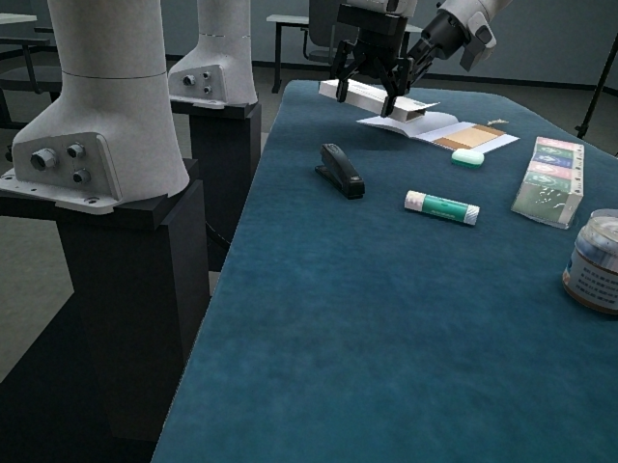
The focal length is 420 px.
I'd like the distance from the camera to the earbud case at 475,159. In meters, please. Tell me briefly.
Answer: Depth: 0.726 m.
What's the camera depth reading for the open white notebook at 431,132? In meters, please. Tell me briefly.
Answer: About 0.897 m from the camera.
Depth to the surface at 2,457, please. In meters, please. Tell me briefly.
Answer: Approximately 0.856 m.
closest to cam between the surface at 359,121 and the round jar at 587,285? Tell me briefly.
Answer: The closer one is the round jar at 587,285.
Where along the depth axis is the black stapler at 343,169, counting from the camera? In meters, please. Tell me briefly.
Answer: About 0.597 m.
